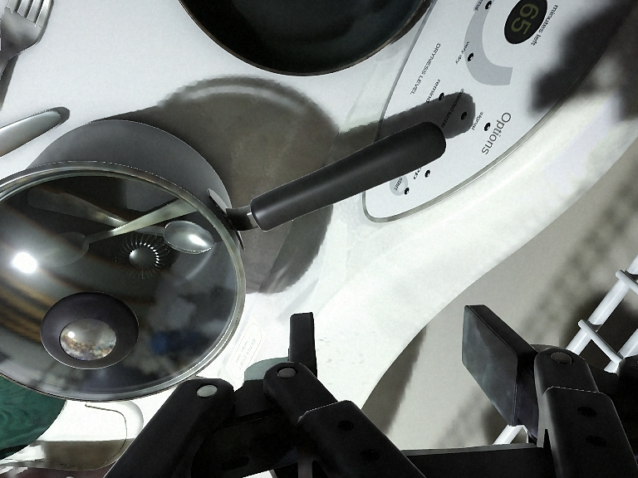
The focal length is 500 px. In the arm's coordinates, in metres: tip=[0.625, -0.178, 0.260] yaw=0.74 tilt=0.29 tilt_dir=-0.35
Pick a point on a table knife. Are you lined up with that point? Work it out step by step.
Table knife: at (20, 133)
Where the gripper would land: (276, 110)
Error right in the image ≈ -0.201 m
Error up in the image ≈ -0.005 m
Image right, in the arm's axes = (cos(yaw), sin(yaw)) = (cos(0.74), sin(0.74)) = (0.738, 0.674)
Image up, in the arm's axes = (-sin(yaw), cos(yaw)) = (-0.674, 0.738)
Move = error right × image right + error up × image up = -0.201 × (0.738, 0.674) + (-0.005) × (-0.674, 0.738) = (-0.145, -0.139) m
Target = tip + move = (0.625, -0.178) + (-0.145, -0.139) = (0.480, -0.317) m
Length of the move = √((-0.145)² + (-0.139)²) = 0.201 m
Lined up (within 0.02 m)? 0.201 ≥ 0.02, so no
